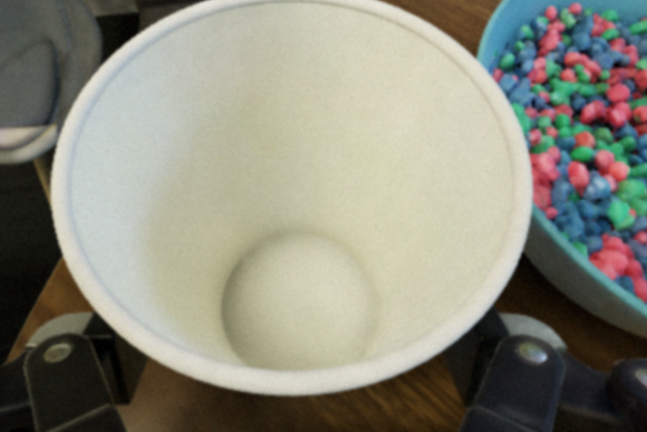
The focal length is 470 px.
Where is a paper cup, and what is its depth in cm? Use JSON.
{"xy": [371, 202], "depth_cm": 15.8}
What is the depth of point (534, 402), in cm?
7.9
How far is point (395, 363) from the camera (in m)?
0.068
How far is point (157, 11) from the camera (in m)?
1.223
